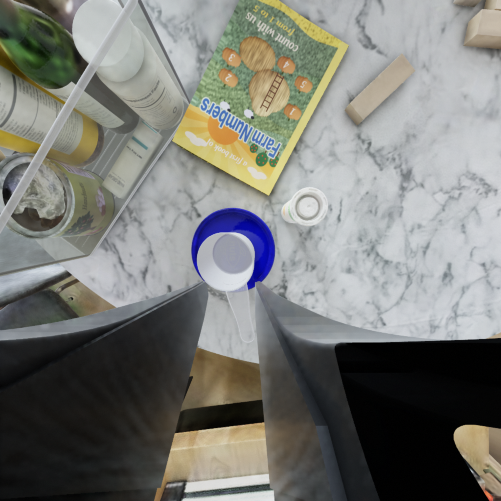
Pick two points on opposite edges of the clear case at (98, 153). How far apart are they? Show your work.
True span: about 24.0 cm
Opposite edges: (36, 268), (160, 40)
Span in pixels = sqrt((160 - 36)^2 + (268 - 40)^2) = 260 px
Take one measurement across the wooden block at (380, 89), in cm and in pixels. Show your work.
True span: about 2.5 cm
Opposite edges: (372, 81), (387, 97)
Span in pixels = sqrt((387 - 372)^2 + (97 - 81)^2) = 22 px
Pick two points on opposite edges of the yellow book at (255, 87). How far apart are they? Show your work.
True span: about 13.0 cm
Opposite edges: (209, 63), (310, 117)
Span in pixels = sqrt((310 - 209)^2 + (117 - 63)^2) = 115 px
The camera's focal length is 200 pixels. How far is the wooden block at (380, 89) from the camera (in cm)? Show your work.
Distance from the camera = focal length * true span / span in pixels = 200 * 2.5 / 22 = 22.7 cm
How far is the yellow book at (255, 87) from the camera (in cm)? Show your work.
Distance from the camera = focal length * true span / span in pixels = 200 * 13.0 / 115 = 22.6 cm
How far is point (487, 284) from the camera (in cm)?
27.3
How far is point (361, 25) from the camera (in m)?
0.236
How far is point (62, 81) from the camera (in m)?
0.161
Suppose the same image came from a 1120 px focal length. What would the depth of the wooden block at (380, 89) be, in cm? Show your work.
Distance from the camera = focal length * true span / span in pixels = 1120 * 2.5 / 22 = 127.3 cm
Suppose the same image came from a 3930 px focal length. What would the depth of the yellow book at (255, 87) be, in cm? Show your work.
Distance from the camera = focal length * true span / span in pixels = 3930 * 13.0 / 115 = 444.3 cm
